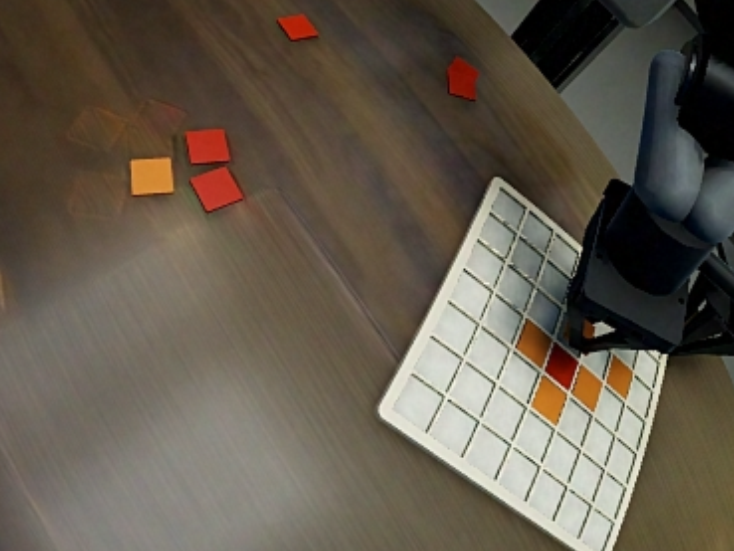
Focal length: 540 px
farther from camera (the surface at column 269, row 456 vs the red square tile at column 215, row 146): the red square tile at column 215, row 146
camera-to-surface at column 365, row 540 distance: 0.282 m
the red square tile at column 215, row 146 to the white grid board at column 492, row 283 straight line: 0.211 m
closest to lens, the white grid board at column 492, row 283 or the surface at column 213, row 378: the surface at column 213, row 378
